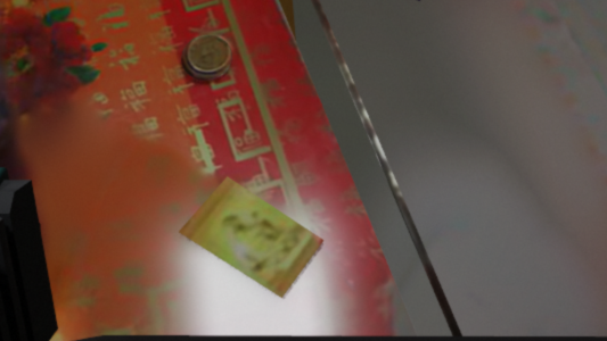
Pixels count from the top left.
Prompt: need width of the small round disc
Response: 0.025 metres or so.

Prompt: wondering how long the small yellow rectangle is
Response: Maybe 0.055 metres.

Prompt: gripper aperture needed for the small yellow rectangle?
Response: Somewhere near 0.032 metres.

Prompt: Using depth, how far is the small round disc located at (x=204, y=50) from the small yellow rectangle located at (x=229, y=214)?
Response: About 0.085 metres, straight-line.

